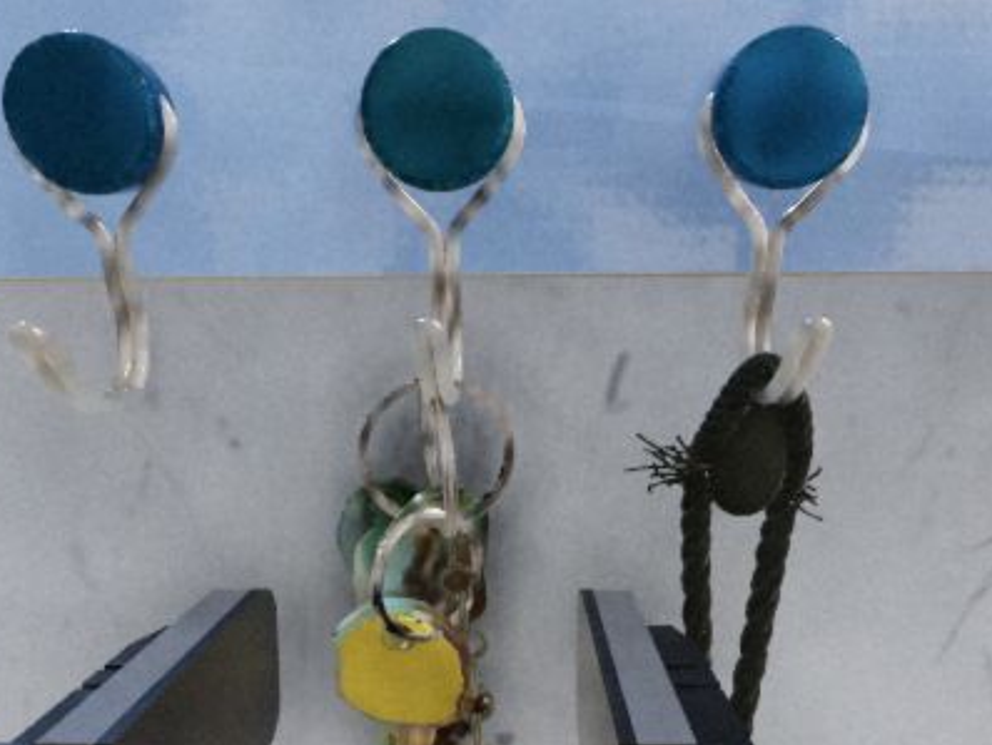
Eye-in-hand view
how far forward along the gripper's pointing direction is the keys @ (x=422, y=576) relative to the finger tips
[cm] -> Around 0.9 cm.
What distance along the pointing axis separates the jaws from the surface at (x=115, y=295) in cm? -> Around 0.8 cm.
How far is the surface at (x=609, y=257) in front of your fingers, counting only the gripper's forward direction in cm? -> Around 1.2 cm.
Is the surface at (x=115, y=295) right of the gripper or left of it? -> Left.
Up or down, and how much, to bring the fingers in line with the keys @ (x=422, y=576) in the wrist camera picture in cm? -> 1.0 cm up.
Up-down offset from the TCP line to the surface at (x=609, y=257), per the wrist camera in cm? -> 5.4 cm up.
